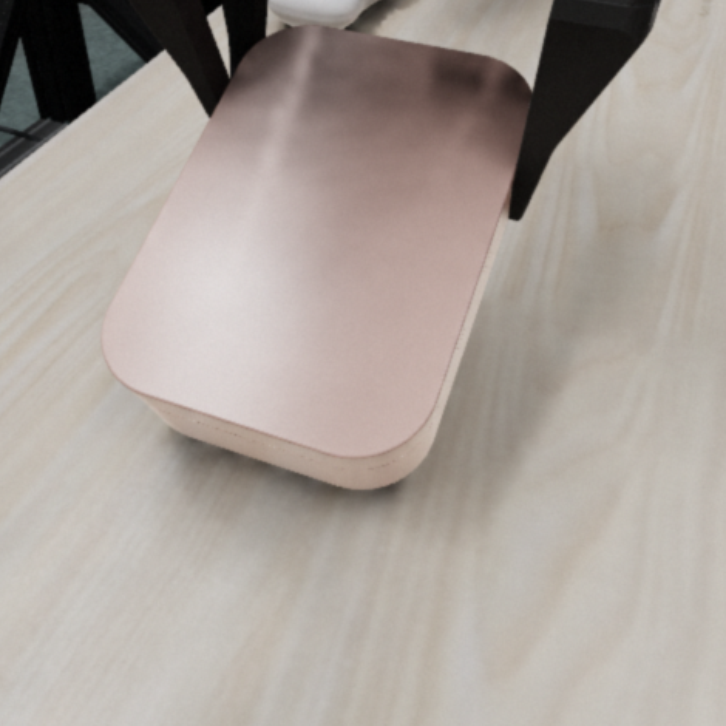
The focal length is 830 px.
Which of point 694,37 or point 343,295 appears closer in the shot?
point 343,295

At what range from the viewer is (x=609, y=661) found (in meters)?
0.195

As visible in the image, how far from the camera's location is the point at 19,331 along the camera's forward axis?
266 mm

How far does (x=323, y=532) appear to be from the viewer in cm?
21.7

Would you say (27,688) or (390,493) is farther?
(390,493)

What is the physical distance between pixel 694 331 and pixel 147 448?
0.181 meters

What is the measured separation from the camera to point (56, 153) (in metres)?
0.345

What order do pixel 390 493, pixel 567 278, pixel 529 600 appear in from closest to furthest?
pixel 529 600 < pixel 390 493 < pixel 567 278

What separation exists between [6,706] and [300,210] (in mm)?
135

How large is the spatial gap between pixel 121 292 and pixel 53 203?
0.437 ft

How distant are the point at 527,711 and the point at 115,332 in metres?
0.131

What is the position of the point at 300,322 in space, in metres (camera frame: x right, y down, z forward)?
(-0.015, -0.010, 0.201)

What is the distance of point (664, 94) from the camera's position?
403mm

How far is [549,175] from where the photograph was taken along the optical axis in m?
0.347

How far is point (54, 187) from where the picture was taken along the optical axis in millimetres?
327

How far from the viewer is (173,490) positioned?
0.735 feet

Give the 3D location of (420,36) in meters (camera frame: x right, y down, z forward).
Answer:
(0.031, -0.177, 0.444)
